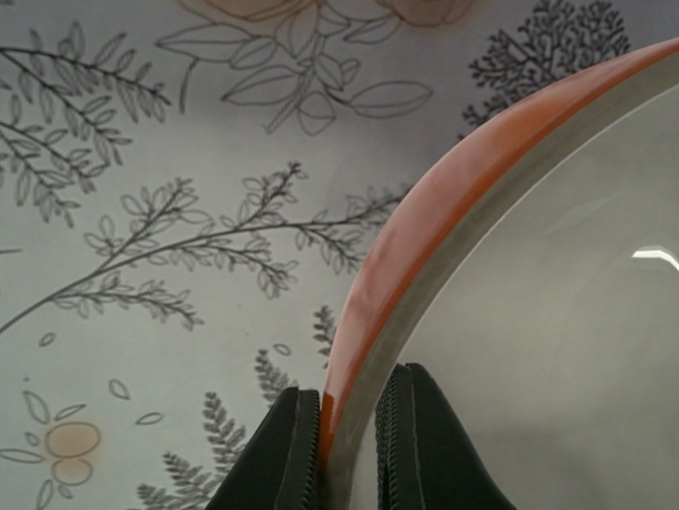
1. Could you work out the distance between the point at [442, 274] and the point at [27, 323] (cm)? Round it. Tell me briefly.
It comes to 12 cm.
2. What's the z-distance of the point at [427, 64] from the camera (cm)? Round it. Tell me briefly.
It's about 15 cm away.
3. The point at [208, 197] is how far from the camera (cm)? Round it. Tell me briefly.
The depth is 15 cm.
